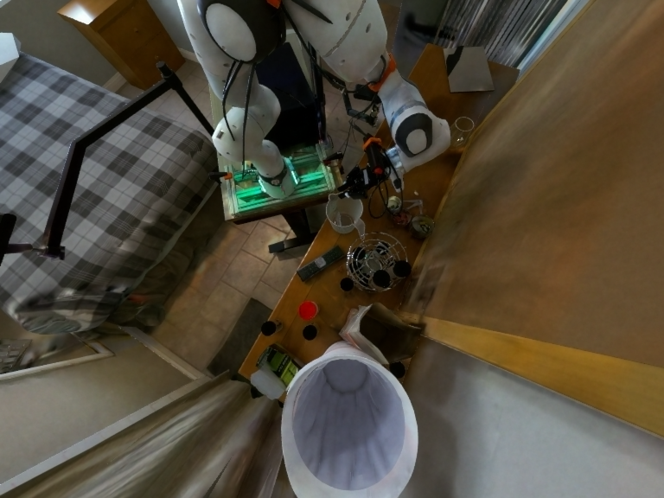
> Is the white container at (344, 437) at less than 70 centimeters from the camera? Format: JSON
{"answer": true}
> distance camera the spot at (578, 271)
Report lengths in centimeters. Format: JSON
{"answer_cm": 21.4}
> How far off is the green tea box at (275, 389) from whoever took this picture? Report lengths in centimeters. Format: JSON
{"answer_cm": 54.2}
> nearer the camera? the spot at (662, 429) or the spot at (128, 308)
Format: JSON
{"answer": "spot at (662, 429)"}
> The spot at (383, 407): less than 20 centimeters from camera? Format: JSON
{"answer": false}
